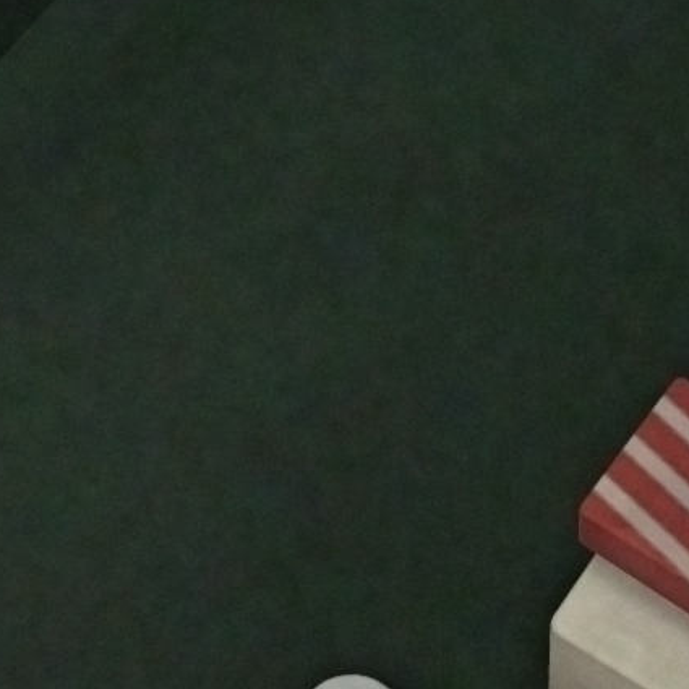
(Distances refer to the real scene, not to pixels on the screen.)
distance from point (602, 642) to point (628, 457) is roughly 24 mm
Measured point to point, point (631, 603) and point (595, 633) are 6 mm apart.
Point (352, 683) and point (663, 611) sit about 44 mm from each other.
In this image, the depth of point (631, 603) is roughly 692 mm.
The estimated depth of point (595, 633) from the camera is 690 mm.
